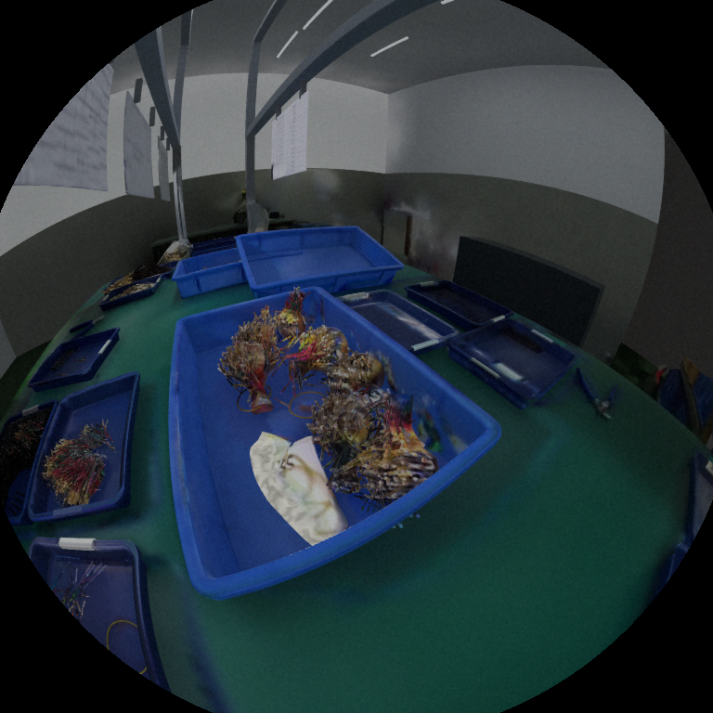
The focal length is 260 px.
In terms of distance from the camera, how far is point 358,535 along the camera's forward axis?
12.2 cm

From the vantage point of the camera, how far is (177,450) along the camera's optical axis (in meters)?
0.16

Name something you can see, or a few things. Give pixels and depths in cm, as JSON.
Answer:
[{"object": "blue tray", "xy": [91, 351], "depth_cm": 36.0}, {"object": "empty light blue crate", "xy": [321, 265], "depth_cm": 66.4}]

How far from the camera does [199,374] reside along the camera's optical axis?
325 millimetres

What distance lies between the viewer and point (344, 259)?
0.71 metres

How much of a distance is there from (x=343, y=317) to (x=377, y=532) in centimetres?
27.8

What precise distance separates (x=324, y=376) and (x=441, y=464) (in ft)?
0.59

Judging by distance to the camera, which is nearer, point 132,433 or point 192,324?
point 132,433

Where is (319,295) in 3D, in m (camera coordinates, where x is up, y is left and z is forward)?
(0.097, 0.059, 0.413)

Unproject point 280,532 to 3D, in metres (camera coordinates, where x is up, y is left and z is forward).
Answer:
(-0.137, 0.059, 0.169)

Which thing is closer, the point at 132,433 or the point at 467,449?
the point at 467,449

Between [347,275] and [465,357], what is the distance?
320 millimetres

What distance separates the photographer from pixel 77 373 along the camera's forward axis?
0.27 metres

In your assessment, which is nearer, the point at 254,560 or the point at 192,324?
the point at 254,560

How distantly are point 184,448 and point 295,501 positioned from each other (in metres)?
0.10

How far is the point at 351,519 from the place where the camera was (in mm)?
183

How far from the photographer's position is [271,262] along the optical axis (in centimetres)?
62.9

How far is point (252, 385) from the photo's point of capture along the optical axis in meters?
0.26
